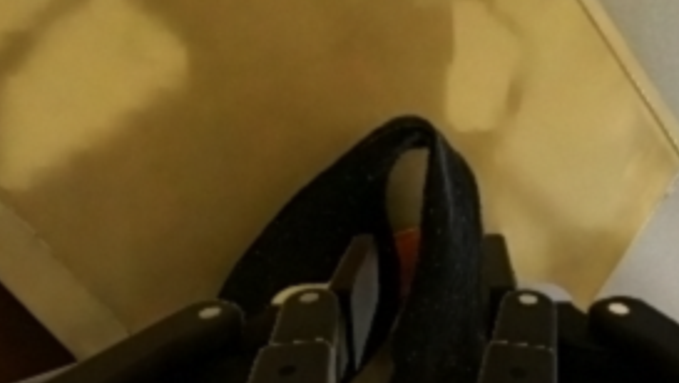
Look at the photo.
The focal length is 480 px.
What depth does the camera see the surface at (438, 26) at?
[A] 61.0 centimeters
[B] 29.5 centimeters
Answer: B
What distance is the surface at (55, 123) from the camera at?
[A] 42.3 centimeters
[B] 76.5 centimeters
[C] 23.4 centimeters
[D] 138.4 centimeters
Answer: C
Tell me the distance from the viewpoint to the surface at (523, 83).
[A] 9.1 centimeters
[B] 20.4 centimeters
[C] 13.6 centimeters
[D] 30.7 centimeters
Answer: D
Where along the depth axis is the surface at (613, 143), counting from the camera?
[A] 61.4 centimeters
[B] 16.9 centimeters
[C] 117.0 centimeters
[D] 32.2 centimeters
Answer: D
From this vantage point, how far off is the surface at (436, 172)?
[A] 31.5 centimeters
[B] 18.9 centimeters
Answer: B
Is the surface at (41, 344) more distant from the camera than 50 centimeters?
[A] No
[B] Yes
Answer: B
Is the surface at (337, 83) less than 61 centimeters out from the lens?
[A] Yes
[B] No
Answer: A
